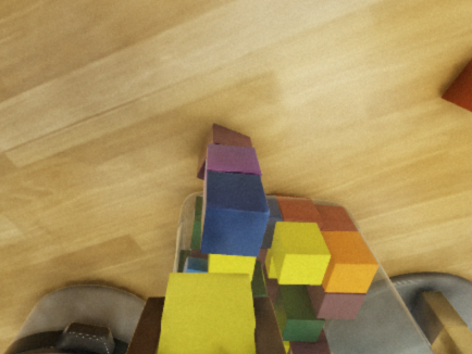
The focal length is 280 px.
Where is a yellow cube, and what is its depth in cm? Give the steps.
Position in the image: (201, 325)
Opposite edges: (160, 339), (254, 339)
Apparent size = 254 − 160 = 94 px
Actual size ≈ 2.5 cm
Depth = focal length × actual size ÷ apparent size = 280 × 2.5 ÷ 94 = 7.4 cm
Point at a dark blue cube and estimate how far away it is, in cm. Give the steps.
Position in the image: (238, 236)
Opposite edges: (232, 255), (239, 173)
Apparent size = √((239 − 232)² + (255 − 173)²) = 82 px
Actual size ≈ 3.4 cm
Depth = focal length × actual size ÷ apparent size = 280 × 3.4 ÷ 82 = 11.6 cm
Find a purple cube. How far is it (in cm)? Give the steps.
Position in the image: (218, 153)
Opposite edges: (205, 170), (260, 170)
Apparent size = 260 − 205 = 55 px
Actual size ≈ 2.6 cm
Depth = focal length × actual size ÷ apparent size = 280 × 2.6 ÷ 55 = 13.2 cm
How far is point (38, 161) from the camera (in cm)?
18.5
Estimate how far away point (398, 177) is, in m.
0.193
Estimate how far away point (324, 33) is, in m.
0.148
